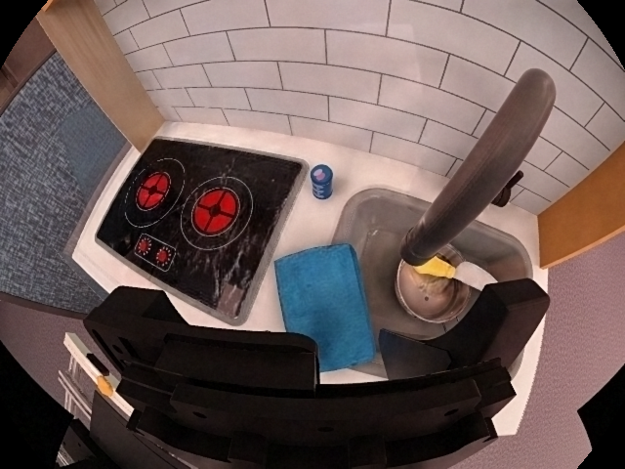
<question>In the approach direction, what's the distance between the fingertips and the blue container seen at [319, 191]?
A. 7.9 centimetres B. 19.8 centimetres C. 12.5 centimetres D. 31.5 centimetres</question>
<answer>C</answer>
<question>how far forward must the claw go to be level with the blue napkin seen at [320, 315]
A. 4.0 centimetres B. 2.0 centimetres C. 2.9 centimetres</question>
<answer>A</answer>
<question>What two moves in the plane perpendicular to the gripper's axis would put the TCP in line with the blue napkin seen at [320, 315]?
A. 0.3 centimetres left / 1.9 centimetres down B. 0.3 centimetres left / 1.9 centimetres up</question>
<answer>A</answer>
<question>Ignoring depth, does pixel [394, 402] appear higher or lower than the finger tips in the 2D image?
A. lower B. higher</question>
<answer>A</answer>
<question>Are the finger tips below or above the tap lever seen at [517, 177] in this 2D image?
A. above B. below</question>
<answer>B</answer>
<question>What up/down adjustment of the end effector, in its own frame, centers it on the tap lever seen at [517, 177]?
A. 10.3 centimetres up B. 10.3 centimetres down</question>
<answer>A</answer>
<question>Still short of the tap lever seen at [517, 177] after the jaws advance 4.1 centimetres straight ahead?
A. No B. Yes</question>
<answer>B</answer>
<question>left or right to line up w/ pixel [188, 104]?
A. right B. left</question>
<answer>B</answer>
